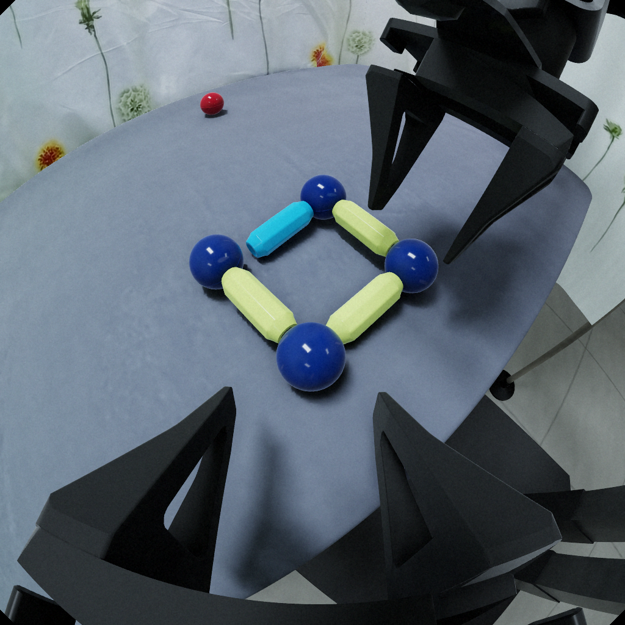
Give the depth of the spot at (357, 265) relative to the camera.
0.199 m.

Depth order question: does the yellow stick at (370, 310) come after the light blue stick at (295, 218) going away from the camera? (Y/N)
N.

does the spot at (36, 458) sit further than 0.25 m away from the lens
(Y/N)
N.

